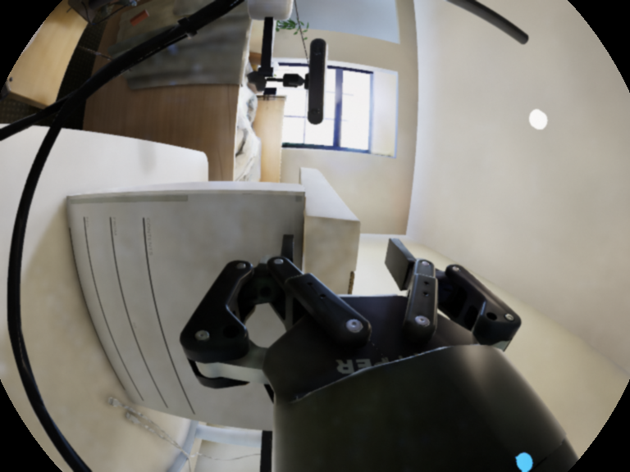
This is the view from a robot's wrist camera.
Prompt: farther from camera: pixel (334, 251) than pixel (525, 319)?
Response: no

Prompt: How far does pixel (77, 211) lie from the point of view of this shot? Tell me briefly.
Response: From the viewpoint of this photo, pixel (77, 211) is 15.9 cm away.

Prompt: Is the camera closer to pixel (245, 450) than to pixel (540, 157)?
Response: yes

